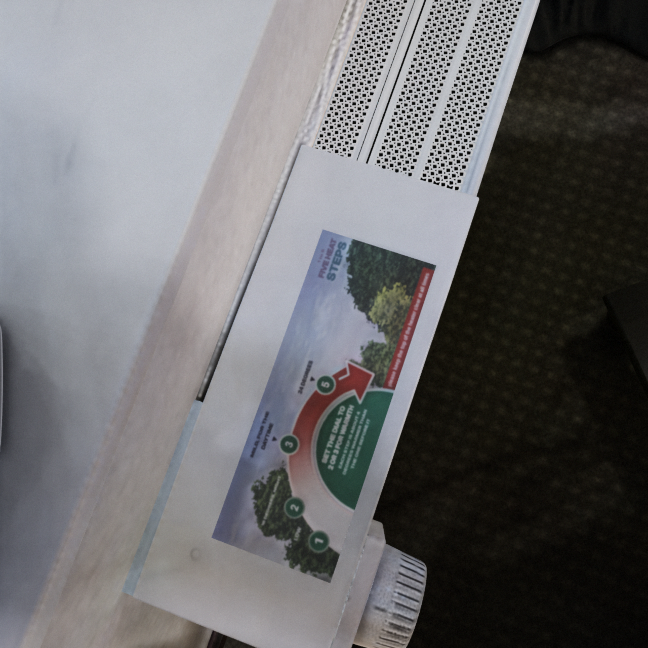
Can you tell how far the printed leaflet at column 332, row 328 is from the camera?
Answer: 16.6 inches
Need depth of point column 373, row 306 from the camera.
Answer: 16.6 inches
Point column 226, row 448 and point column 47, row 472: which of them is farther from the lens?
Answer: point column 226, row 448
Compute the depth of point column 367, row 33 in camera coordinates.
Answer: 18.3 inches
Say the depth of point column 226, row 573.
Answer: 15.9 inches
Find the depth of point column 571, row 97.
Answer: 42.6 inches
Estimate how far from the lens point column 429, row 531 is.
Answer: 38.7 inches
